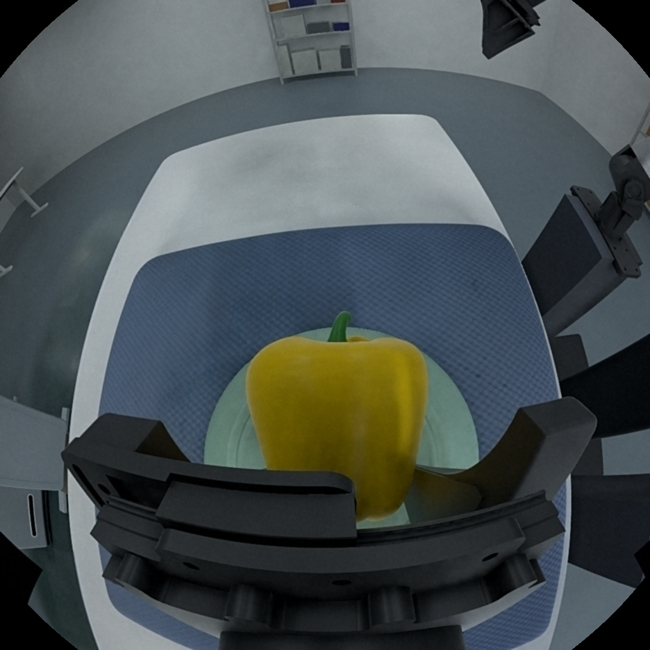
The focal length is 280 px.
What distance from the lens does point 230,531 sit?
29 mm

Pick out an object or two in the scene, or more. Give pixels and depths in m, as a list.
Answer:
- yellow pepper (374, 417): 0.090 m

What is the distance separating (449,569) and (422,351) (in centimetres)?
18.5

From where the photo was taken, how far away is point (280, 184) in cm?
37.5

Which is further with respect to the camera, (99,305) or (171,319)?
(99,305)

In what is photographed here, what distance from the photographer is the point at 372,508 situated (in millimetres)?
91

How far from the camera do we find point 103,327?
31.3 centimetres

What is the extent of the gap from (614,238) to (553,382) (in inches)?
13.93

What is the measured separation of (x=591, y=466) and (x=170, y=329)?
55.45 inches

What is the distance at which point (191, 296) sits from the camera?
0.808ft

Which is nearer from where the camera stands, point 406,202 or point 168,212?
point 406,202

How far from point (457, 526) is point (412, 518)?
10.2 centimetres

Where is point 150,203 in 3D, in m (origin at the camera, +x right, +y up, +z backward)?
(-0.322, 0.224, -0.416)

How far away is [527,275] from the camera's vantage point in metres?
0.496

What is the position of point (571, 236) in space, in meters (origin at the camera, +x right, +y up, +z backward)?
(0.423, 0.152, -0.334)

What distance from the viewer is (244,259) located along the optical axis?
256mm

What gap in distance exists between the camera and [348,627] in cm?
2.3

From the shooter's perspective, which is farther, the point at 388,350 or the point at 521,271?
the point at 521,271
